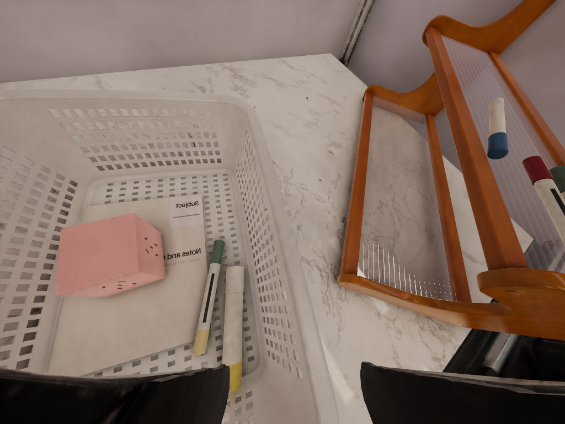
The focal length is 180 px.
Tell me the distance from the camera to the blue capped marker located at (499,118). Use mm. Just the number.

195

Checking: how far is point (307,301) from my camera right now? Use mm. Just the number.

135

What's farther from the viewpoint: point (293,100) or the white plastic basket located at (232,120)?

point (293,100)

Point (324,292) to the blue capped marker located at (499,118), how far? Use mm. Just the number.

285

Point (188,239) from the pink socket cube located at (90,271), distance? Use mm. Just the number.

94

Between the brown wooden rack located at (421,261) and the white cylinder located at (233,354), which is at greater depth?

brown wooden rack

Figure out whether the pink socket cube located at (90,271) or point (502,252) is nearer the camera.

point (502,252)

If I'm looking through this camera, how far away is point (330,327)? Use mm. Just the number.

225

